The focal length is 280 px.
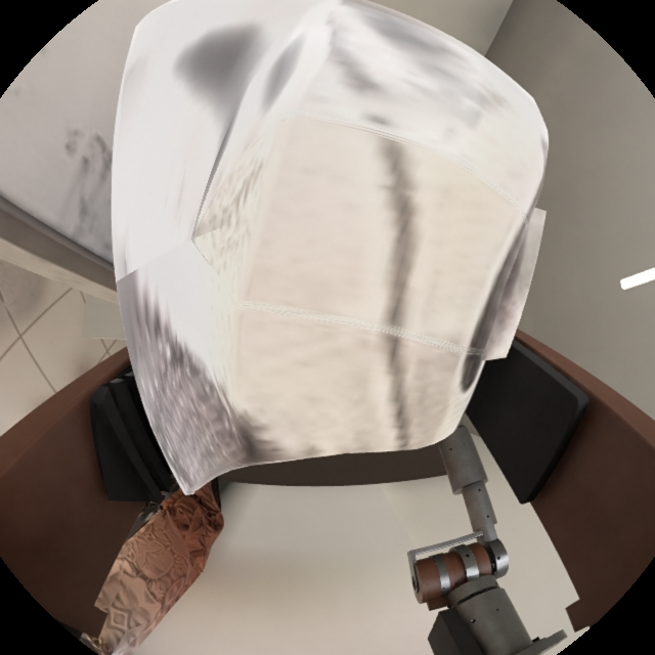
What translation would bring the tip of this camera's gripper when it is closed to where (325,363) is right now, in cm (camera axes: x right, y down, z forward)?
(-0.3, -0.6, -2.7)

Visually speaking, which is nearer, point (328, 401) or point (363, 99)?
point (363, 99)

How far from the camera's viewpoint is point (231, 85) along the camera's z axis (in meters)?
0.020

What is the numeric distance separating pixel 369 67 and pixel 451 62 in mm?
11

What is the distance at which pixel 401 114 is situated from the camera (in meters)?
0.023

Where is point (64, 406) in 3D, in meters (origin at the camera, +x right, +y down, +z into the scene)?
(-0.037, 0.011, 0.025)

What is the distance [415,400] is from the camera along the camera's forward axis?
0.149 feet

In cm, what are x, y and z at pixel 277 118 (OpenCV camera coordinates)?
(-0.5, -2.1, 2.2)

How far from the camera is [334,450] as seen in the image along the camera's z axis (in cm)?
4.8

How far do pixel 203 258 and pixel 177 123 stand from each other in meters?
0.017

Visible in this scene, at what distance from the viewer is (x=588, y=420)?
1.06 inches

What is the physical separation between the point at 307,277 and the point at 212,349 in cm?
1.6

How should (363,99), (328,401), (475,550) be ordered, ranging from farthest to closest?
1. (475,550)
2. (328,401)
3. (363,99)

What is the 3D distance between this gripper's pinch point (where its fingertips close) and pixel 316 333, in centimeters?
3.1

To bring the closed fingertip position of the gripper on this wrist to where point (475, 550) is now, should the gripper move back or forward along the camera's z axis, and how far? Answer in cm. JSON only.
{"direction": "forward", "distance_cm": 23.0}

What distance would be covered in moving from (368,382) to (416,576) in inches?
18.78

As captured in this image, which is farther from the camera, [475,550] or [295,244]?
[475,550]

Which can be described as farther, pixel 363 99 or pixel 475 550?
pixel 475 550

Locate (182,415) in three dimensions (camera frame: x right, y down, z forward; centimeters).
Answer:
(-2.3, 1.4, 3.8)

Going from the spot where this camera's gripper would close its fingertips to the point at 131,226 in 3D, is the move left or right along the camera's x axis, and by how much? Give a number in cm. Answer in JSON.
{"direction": "left", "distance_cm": 2.8}

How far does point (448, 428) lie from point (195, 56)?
0.258 ft

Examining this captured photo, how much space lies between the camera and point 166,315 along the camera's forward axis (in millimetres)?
32

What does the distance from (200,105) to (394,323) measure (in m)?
0.037

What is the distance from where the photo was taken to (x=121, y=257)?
0.095 ft

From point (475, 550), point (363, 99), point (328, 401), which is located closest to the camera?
point (363, 99)

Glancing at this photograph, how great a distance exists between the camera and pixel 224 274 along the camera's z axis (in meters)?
0.030

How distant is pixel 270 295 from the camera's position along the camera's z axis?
0.111 feet
